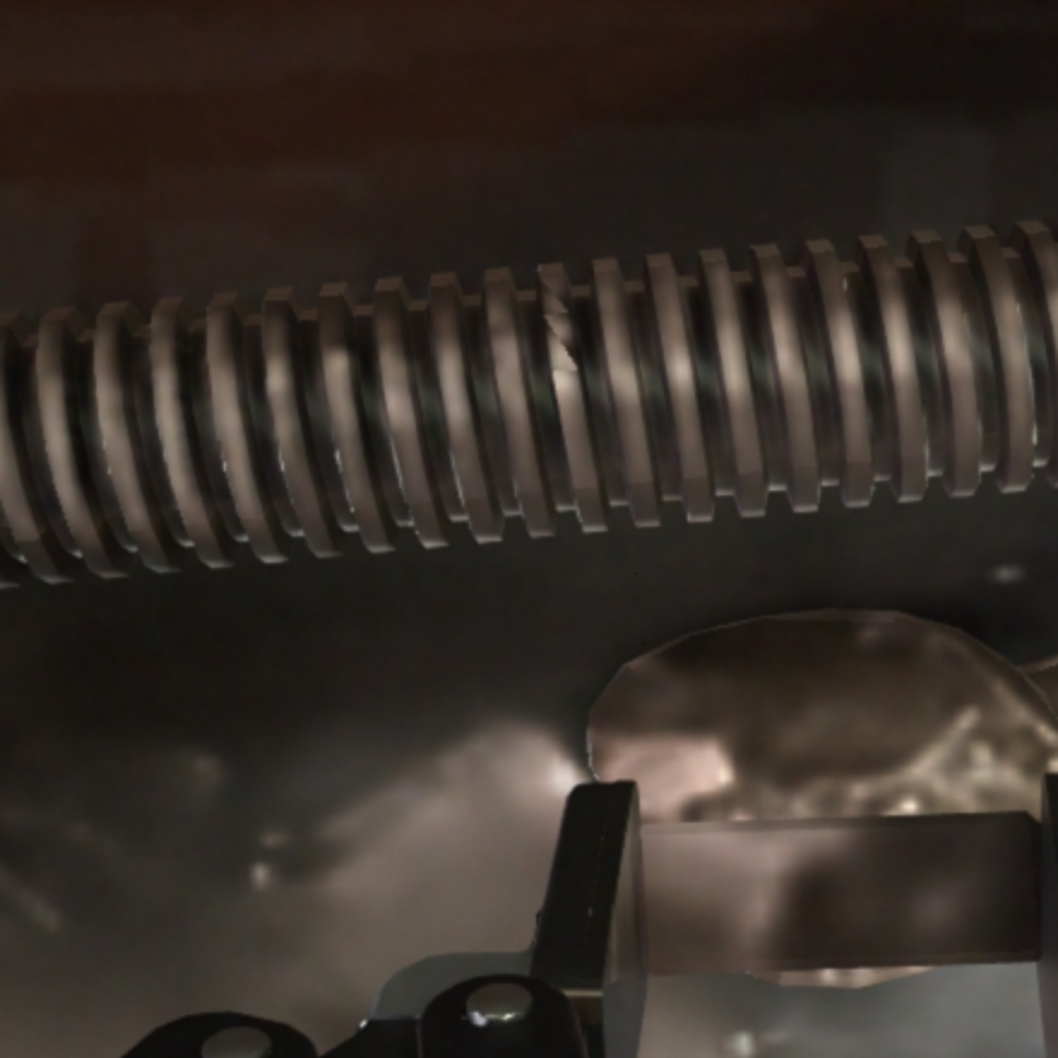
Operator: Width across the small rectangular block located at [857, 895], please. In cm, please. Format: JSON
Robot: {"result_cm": 1.4}
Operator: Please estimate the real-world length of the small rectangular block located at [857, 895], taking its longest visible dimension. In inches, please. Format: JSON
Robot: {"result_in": 1.5}
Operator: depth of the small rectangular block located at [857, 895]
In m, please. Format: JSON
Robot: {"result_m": 0.213}
